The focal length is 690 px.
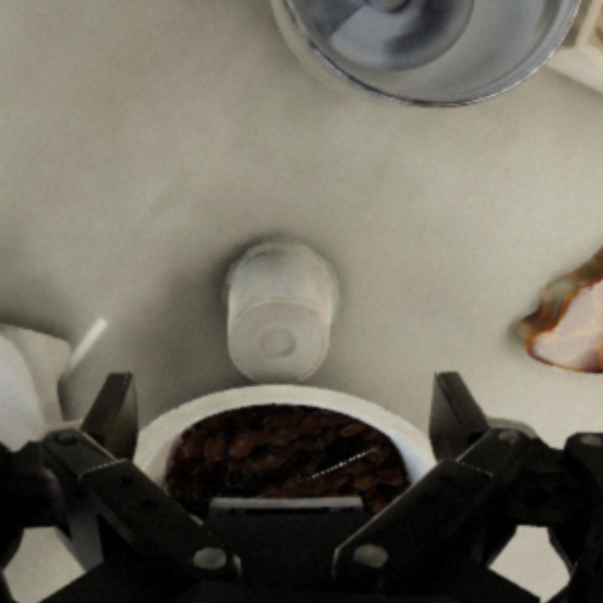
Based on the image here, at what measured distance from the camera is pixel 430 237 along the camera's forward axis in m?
0.290

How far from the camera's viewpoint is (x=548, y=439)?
32.5 centimetres

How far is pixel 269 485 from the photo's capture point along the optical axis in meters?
0.285

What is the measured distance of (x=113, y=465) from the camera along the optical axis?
0.428 feet

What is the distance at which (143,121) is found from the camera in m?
0.275

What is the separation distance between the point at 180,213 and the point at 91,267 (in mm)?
49

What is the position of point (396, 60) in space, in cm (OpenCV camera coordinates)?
(3.7, -9.3, 25.2)

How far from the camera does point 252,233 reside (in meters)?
0.291

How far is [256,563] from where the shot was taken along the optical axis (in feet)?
0.375

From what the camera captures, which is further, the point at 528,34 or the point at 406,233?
the point at 406,233

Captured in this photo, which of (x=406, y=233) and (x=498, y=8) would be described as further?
(x=406, y=233)

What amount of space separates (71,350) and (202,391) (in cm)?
6.5

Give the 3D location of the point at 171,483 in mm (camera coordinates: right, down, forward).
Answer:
(-58, 84, 302)

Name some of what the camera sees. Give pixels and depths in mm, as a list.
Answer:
- white bowl (409, 441): 260 mm
- small whitish container (274, 293): 250 mm

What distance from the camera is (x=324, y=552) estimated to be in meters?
0.118

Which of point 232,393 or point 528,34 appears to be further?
point 232,393

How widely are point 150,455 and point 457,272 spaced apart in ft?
0.498

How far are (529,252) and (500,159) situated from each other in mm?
44
